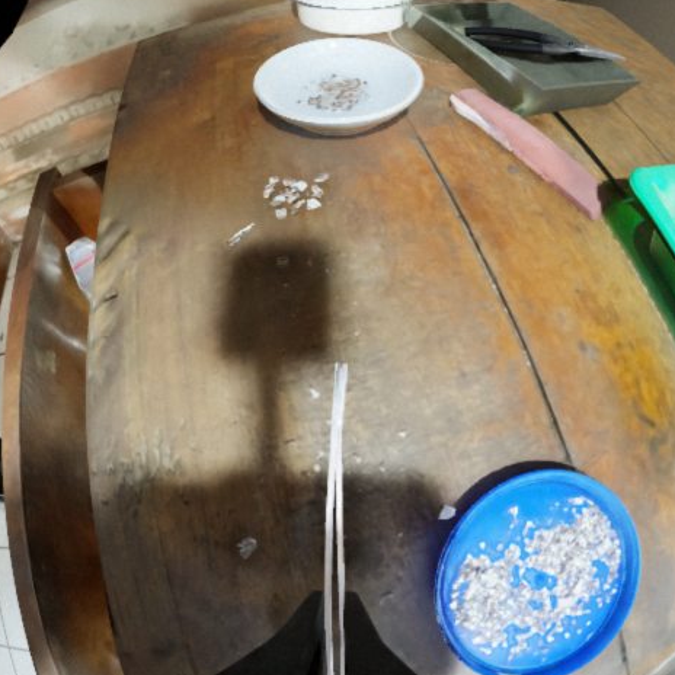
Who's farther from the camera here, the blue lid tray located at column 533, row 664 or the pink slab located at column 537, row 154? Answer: The pink slab.
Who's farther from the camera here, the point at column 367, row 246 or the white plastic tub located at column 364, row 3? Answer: The white plastic tub located at column 364, row 3.
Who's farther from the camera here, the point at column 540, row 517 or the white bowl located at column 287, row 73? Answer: The white bowl located at column 287, row 73.
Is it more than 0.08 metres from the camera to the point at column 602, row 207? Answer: Yes.
